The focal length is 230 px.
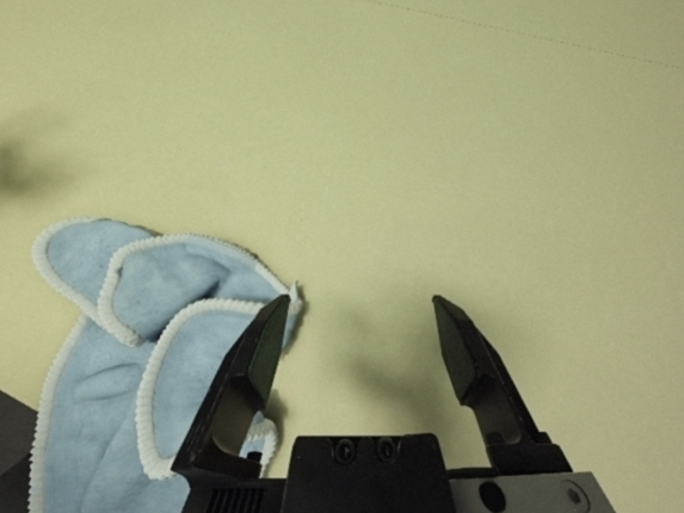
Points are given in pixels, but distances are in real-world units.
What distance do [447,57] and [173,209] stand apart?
15.00 inches

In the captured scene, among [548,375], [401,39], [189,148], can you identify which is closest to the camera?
[548,375]

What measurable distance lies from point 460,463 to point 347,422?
91 millimetres

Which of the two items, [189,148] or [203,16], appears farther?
[203,16]

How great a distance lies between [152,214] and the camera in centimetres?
26.4

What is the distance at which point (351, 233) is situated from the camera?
0.768 feet

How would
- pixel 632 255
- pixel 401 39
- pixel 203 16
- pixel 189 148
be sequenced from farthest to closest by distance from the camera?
pixel 203 16, pixel 401 39, pixel 189 148, pixel 632 255

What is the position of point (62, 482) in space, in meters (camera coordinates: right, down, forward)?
(-0.211, 0.174, 0.188)

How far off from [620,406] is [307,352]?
25.8 cm

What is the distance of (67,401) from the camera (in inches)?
8.02

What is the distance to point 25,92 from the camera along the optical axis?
1.121ft

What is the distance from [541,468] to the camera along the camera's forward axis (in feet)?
0.189

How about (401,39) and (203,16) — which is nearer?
(401,39)

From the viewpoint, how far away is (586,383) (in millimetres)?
172

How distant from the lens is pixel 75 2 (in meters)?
0.398

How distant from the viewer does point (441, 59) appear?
297mm

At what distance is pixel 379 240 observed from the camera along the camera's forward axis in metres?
0.229

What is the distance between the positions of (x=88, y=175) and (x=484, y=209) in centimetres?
44.0

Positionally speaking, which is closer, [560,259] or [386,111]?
[560,259]

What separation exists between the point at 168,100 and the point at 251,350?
369 mm

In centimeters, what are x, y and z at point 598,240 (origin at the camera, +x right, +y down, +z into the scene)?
(25.2, -1.5, 20.6)

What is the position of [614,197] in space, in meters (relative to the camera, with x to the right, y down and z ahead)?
(0.282, -0.060, 0.218)

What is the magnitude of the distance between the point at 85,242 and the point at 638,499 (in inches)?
19.47
